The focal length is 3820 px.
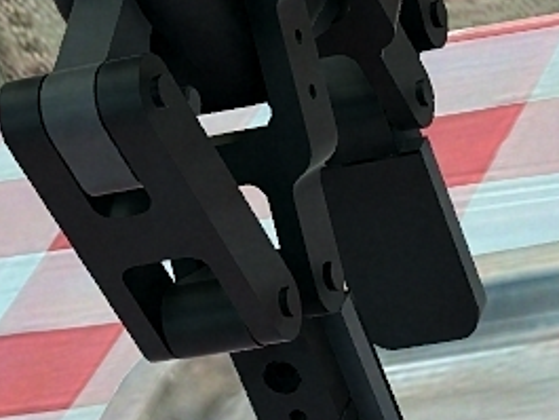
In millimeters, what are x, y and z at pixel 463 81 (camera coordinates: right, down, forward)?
(46, -32, 959)

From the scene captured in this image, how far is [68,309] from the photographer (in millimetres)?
924

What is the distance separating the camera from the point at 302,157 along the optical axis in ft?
1.983

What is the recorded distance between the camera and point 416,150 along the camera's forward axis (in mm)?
662

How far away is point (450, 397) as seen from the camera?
82.3 centimetres

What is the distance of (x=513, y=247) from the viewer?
2.868ft

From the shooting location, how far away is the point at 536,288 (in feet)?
2.739

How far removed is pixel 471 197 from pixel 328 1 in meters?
0.266

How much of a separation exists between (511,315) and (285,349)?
0.737ft

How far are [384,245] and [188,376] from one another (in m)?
0.190

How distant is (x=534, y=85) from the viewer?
3.091ft

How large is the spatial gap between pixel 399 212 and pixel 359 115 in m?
0.019

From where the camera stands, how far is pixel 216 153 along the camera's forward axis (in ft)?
1.912

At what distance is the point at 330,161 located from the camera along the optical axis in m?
0.668

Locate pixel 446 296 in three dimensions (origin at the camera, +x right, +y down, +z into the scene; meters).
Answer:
(0.029, 0.015, 0.674)

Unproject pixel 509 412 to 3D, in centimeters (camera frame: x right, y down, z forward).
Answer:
(4.9, 4.3, 80.8)

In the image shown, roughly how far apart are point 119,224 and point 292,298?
3.2cm
